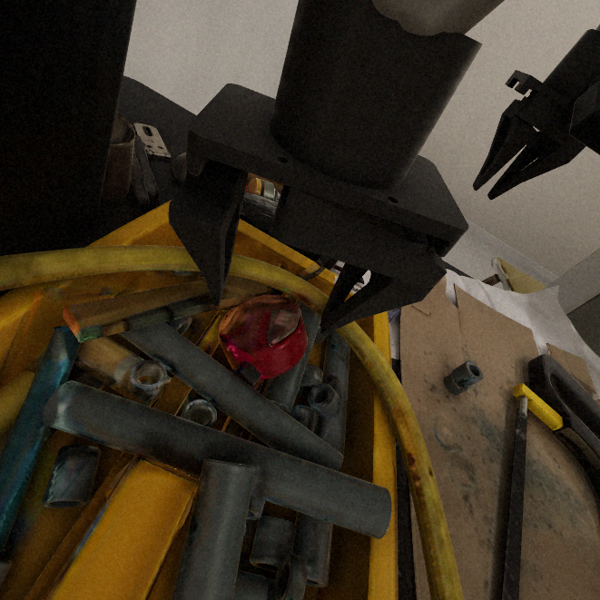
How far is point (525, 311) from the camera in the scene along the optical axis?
19.69 inches

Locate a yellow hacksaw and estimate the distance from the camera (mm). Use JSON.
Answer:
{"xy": [556, 388], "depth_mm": 372}

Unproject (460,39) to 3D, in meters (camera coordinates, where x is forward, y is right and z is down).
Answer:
(0.089, 0.042, -0.069)

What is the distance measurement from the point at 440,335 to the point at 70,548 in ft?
1.091

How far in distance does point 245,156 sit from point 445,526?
0.182m

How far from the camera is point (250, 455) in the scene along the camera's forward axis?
0.459ft

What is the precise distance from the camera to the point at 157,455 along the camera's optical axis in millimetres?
136

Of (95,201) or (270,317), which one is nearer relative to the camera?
(270,317)

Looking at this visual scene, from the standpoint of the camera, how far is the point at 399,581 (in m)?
0.182

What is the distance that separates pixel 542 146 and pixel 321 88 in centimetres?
35.1

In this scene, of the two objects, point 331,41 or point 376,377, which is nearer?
point 331,41

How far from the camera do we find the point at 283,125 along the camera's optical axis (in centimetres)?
11.1

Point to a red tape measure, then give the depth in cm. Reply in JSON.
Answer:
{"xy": [256, 324], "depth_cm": 19.7}

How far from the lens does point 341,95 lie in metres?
0.096

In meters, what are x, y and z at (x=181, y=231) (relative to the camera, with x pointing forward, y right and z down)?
(0.126, -0.045, -0.026)

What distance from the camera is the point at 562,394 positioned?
1.211 feet

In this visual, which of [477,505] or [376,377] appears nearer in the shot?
[376,377]

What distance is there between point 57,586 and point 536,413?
391 millimetres

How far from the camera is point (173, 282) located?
0.243 m
